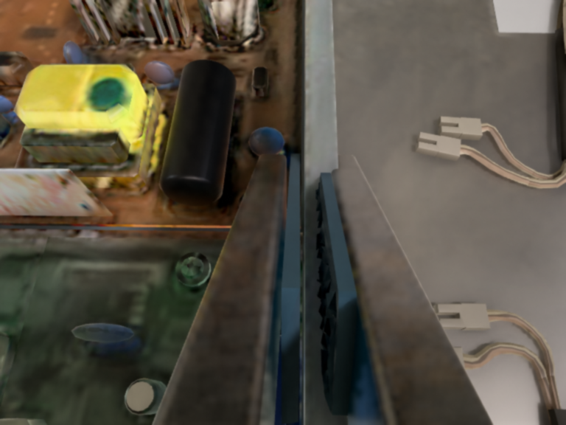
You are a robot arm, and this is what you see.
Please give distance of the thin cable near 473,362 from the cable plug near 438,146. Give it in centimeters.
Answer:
My estimate is 6.4 centimeters.
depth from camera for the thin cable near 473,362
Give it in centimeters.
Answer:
Looks like 10.5 centimeters.
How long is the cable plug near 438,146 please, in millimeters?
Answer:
That's around 13 millimeters.
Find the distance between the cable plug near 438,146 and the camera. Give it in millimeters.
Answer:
About 130 millimeters.
